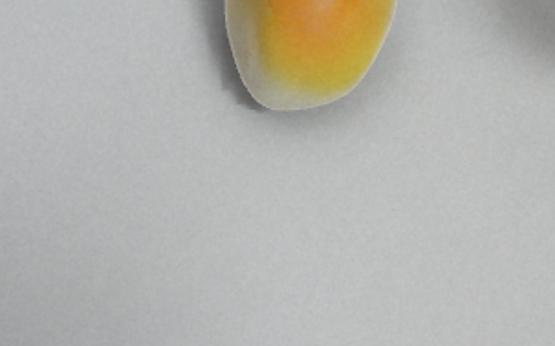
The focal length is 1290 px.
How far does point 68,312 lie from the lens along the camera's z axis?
1.239 feet

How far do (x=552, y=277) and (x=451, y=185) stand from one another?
40mm

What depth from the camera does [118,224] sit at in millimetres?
386

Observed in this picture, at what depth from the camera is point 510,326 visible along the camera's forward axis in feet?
1.198

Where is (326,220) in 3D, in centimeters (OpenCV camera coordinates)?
(1.5, 1.4, 38.1)

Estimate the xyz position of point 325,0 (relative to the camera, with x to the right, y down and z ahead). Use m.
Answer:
(0.013, -0.048, 0.355)

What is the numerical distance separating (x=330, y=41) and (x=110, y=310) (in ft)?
0.330

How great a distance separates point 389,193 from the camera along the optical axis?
383mm

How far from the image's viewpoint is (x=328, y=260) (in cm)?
37.7

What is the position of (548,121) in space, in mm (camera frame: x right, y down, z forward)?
(82, -16, 387)

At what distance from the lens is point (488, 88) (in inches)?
15.47

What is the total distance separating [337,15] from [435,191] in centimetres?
6.3

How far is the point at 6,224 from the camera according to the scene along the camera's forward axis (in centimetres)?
38.9

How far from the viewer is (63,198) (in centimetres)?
39.1

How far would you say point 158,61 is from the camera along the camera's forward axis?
406mm
